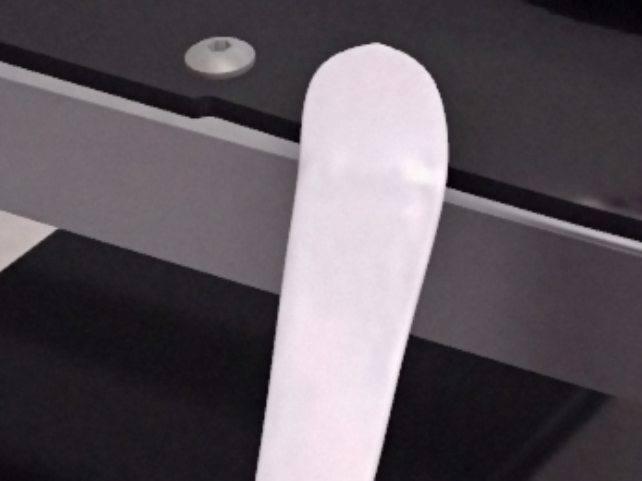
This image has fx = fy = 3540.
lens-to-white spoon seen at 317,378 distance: 35.8 centimeters
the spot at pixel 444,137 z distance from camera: 38.7 centimeters
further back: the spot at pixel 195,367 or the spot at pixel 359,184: the spot at pixel 195,367
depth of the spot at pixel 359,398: 35.6 centimeters
